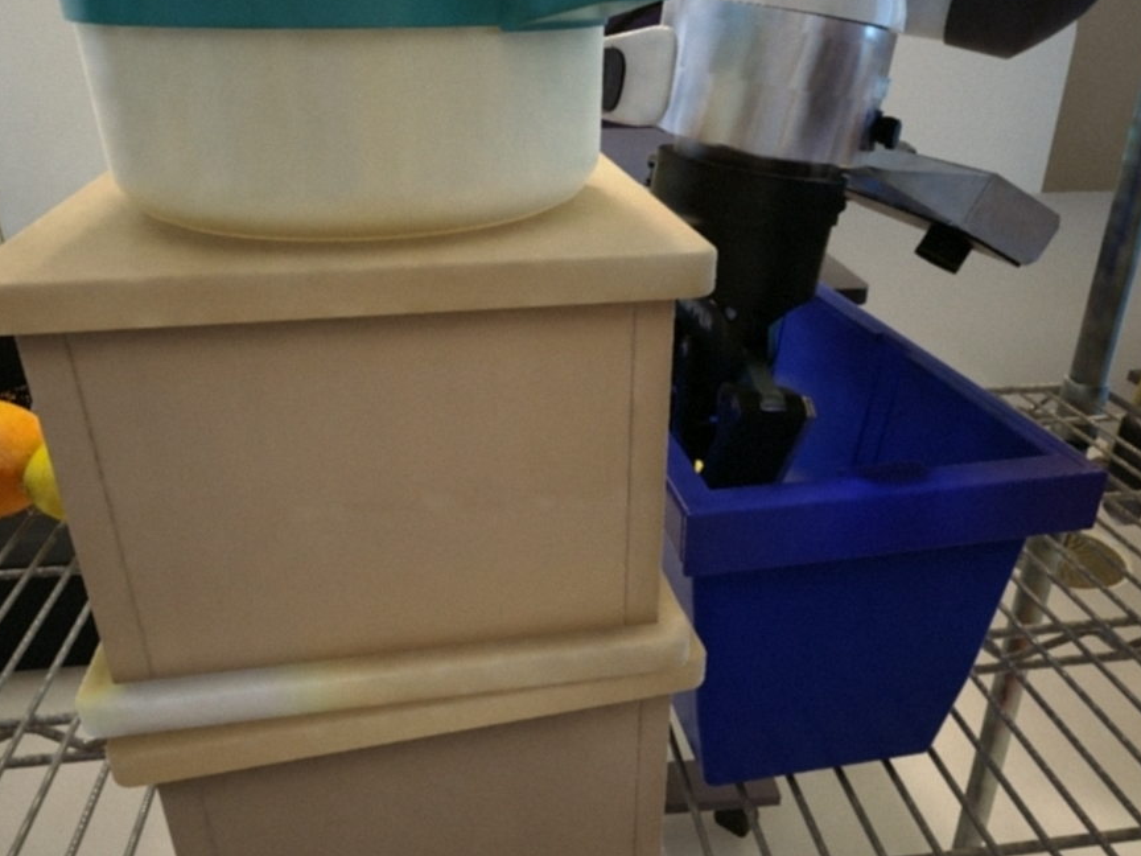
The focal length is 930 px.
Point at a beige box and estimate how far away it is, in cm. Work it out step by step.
Location: (342, 427)
Opposite edges: (50, 461), (670, 386)
Size in the image = sqrt((670 - 50)^2 + (461 - 386)^2) = 625 px
True size ≈ 13.5 cm
Depth = focal length * true size / size in the image = 930 * 13.5 / 625 = 20.1 cm
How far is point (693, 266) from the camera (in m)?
0.194
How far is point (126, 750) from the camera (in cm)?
21.8
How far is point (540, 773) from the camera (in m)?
0.261
